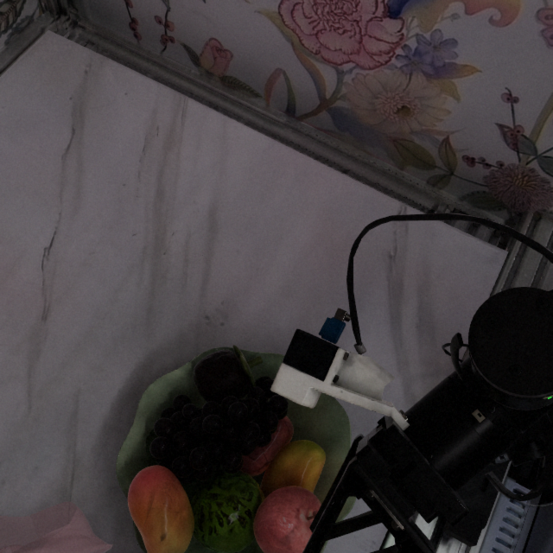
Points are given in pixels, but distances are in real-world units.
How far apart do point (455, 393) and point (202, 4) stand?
65.3 centimetres

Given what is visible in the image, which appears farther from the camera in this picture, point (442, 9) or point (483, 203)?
point (483, 203)

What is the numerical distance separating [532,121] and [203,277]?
1.376 feet

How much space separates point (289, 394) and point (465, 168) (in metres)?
0.533

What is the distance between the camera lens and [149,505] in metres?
0.542

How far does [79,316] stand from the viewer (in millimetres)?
721

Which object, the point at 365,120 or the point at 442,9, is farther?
the point at 365,120

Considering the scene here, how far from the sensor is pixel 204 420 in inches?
22.68

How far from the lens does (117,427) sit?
0.671 metres

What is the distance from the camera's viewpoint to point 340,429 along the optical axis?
636 mm

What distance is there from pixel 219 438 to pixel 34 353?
0.784ft

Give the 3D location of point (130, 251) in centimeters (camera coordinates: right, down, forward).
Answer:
(-17.5, -3.0, 76.3)

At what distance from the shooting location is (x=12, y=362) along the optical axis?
0.692 metres

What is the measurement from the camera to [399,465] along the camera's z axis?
372 millimetres

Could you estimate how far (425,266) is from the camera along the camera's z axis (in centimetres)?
78.7

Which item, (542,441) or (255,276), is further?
(255,276)

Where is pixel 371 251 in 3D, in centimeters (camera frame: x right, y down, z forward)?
(11.7, -3.0, 79.0)
